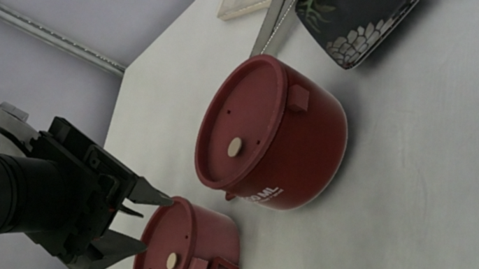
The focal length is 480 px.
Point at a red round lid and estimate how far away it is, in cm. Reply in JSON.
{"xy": [238, 140], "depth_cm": 48.4}
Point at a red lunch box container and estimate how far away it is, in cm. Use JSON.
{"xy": [294, 142], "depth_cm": 44.7}
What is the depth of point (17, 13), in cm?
121.1
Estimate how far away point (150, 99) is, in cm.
107.2
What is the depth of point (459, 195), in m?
0.374
